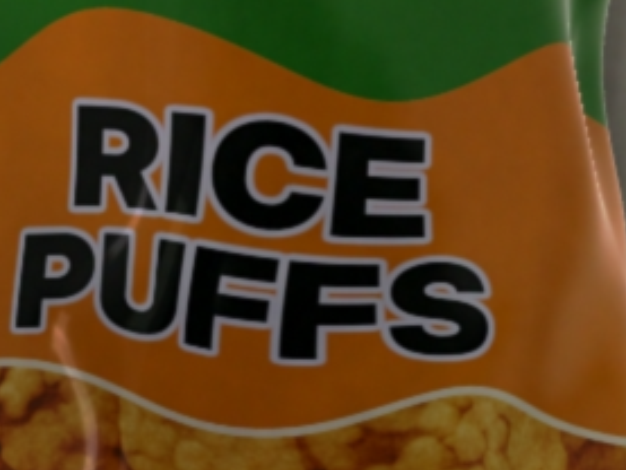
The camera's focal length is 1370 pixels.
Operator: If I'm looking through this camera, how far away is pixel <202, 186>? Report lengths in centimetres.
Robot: Depth: 13.7 centimetres.
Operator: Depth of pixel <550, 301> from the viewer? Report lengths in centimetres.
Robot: Depth: 14.5 centimetres.
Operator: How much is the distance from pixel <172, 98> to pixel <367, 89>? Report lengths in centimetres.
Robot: 1.9 centimetres
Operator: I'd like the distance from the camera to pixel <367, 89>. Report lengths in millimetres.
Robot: That's 135 millimetres.
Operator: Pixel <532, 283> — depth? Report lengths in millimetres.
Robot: About 143 millimetres from the camera.
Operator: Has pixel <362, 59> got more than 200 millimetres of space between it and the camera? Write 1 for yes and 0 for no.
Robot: 0
